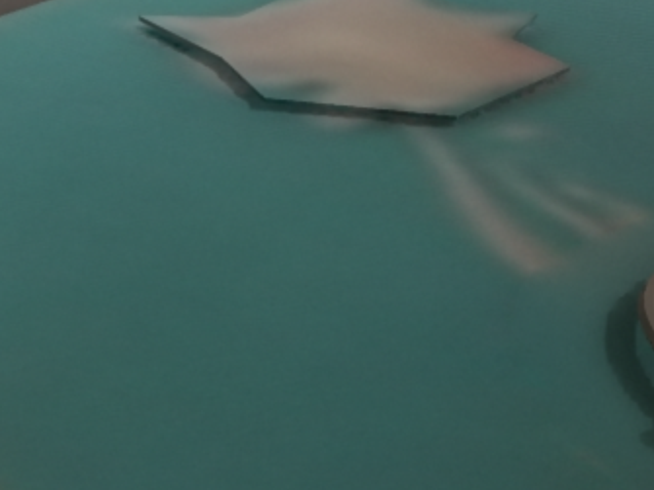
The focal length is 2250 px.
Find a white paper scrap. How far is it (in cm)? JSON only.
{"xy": [422, 34], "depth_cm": 43.8}
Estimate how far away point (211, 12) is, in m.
0.45
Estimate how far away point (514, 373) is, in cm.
35.9
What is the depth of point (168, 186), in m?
0.40
